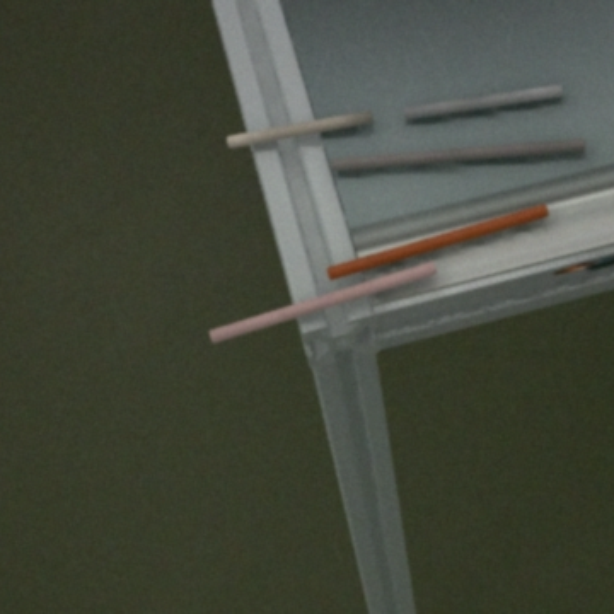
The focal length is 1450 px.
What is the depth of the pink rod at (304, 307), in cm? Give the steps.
Physical span ≈ 13.9 cm
Opposite edges: (209, 337), (434, 267)
Span in the image = √((434 − 209)² + (337 − 267)²) = 236 px
Distance = focal length × physical span ÷ span in the image = 1450 × 13.9 ÷ 236 = 85.4 cm
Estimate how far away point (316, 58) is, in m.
0.97
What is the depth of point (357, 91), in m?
0.96
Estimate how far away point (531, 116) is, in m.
0.94
